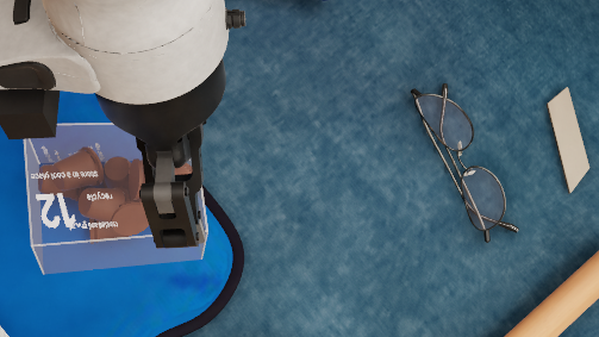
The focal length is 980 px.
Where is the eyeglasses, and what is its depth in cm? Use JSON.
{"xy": [455, 137], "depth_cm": 78.5}
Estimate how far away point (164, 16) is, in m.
0.456
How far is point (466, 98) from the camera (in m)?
0.820
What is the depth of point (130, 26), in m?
0.454
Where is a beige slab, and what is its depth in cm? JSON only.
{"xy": [562, 136], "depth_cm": 82.0}
